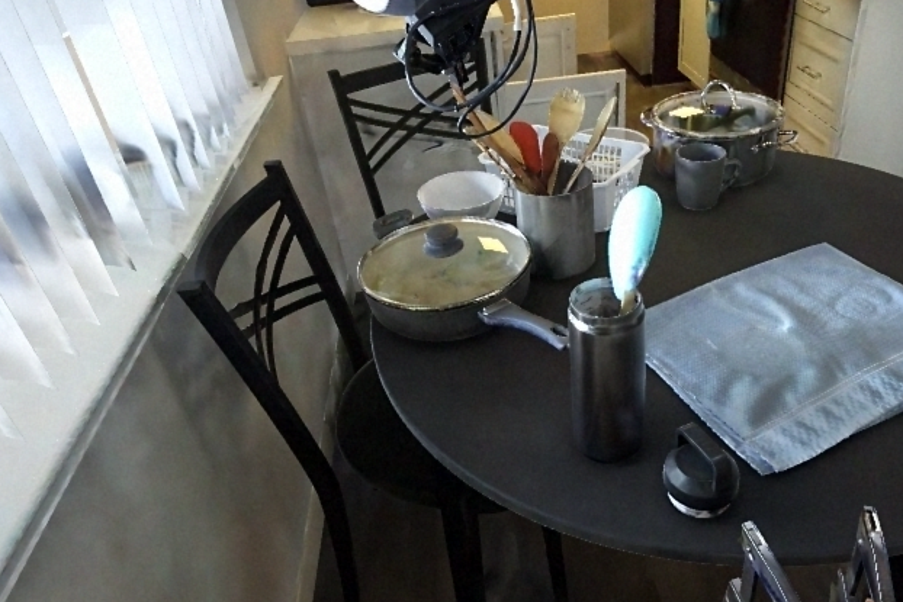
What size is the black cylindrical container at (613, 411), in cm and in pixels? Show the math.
Actual size ~ 22.0 cm
Edges: (606, 277), (606, 464)
Size in pixels = 464 - 277 = 187 px
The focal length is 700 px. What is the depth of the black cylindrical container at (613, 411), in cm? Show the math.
Distance = focal length * actual size / size in pixels = 700 * 22.0 / 187 = 82.4 cm
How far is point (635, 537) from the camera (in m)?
0.734
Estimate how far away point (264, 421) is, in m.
1.440
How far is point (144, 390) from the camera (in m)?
0.964
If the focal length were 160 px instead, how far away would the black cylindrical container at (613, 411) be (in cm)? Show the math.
Distance = focal length * actual size / size in pixels = 160 * 22.0 / 187 = 18.8 cm
